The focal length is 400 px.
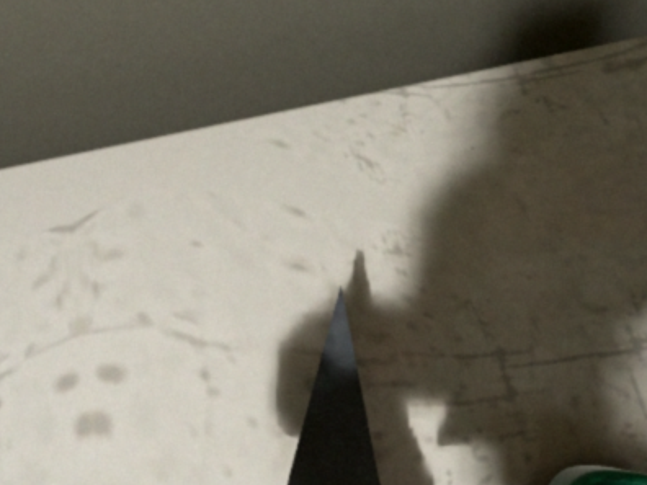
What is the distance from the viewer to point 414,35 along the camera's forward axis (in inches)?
15.00

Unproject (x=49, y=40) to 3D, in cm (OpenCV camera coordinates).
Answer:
(-22.0, -16.5, 30.0)

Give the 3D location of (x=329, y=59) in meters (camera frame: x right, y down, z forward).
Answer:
(0.003, -0.187, 0.389)

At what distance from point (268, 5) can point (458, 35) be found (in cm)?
19.7

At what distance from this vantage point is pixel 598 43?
0.456 meters

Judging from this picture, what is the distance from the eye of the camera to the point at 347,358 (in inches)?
6.36

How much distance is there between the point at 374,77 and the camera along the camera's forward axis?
43.2 cm

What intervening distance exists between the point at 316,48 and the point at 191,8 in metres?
0.119

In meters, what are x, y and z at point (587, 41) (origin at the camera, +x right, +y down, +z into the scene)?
(0.293, -0.232, 0.449)

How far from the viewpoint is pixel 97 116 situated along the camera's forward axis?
0.400 m

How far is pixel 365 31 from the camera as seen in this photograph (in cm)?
36.3

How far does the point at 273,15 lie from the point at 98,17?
0.447ft

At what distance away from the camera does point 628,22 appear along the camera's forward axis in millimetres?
430

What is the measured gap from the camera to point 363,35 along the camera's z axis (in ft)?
1.204

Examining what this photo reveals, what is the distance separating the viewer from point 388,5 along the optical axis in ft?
1.113
